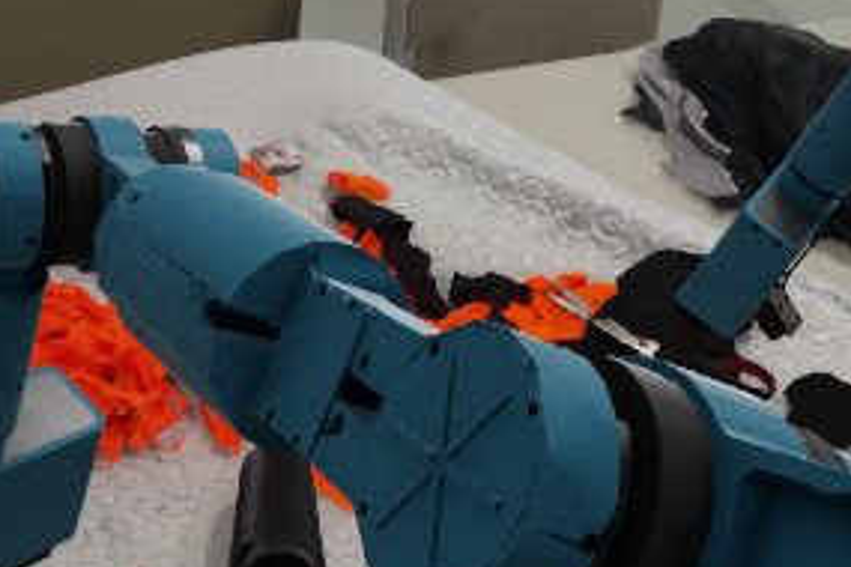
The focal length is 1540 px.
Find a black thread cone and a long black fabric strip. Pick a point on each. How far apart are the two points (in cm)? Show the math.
Black thread cone: pixel (285, 541), depth ≈ 86.5 cm
Long black fabric strip: pixel (413, 258), depth ≈ 114.2 cm
Gap across the image ≈ 20.9 cm
Depth gap = 114.2 - 86.5 = 27.7 cm
Total distance = sqrt(gap across the image^2 + depth gap^2) = sqrt(20.9^2 + 27.7^2) = 34.7 cm
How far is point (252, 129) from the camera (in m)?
1.261
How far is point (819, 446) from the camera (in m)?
0.427
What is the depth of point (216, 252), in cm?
46.4
